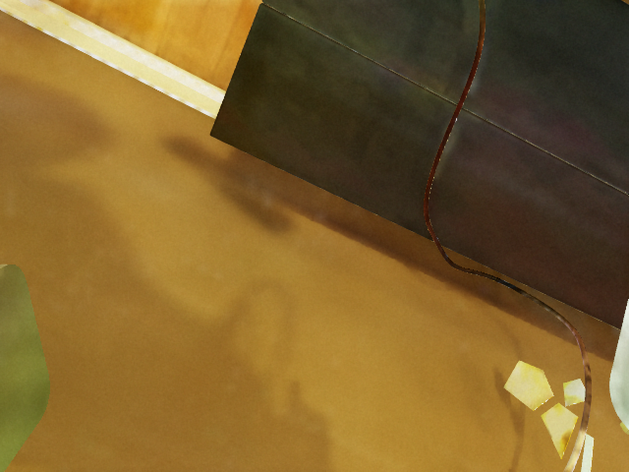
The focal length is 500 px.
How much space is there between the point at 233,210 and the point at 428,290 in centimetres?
34.9

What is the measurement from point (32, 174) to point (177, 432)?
14.37 inches

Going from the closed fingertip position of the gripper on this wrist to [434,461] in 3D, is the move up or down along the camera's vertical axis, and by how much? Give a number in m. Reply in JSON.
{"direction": "down", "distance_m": 0.223}

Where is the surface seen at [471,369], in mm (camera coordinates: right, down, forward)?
(218, 185, 694)

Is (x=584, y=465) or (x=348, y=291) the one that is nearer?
(x=584, y=465)

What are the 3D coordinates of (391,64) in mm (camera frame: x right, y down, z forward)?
(92, -204, 593)

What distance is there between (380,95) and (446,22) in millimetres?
109

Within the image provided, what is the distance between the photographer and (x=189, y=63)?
1049mm

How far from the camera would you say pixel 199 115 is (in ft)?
3.205

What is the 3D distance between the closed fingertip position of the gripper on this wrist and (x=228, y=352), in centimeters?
44.9

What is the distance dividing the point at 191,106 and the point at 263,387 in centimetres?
67.9

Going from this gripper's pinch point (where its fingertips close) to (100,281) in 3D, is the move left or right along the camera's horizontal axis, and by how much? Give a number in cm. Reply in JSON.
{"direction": "left", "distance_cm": 21.5}

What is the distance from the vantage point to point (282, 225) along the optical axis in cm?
77.3

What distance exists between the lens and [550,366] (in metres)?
0.818

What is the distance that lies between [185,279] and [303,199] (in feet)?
1.217

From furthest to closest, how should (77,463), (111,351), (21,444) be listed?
1. (111,351)
2. (77,463)
3. (21,444)

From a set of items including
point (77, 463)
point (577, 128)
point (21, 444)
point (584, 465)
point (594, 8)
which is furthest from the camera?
point (577, 128)

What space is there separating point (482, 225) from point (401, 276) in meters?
0.185

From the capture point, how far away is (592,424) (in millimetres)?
729

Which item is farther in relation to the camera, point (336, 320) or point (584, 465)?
point (336, 320)

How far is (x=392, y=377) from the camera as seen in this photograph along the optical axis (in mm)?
596

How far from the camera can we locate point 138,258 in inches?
21.74

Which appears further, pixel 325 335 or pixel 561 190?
pixel 561 190

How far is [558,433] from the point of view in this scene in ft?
1.731

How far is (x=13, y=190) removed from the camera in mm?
545

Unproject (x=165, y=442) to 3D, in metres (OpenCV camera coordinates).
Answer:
(-0.117, 0.162, 0.392)

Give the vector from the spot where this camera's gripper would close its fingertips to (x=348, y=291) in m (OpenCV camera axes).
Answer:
(0.046, 0.069, 0.632)
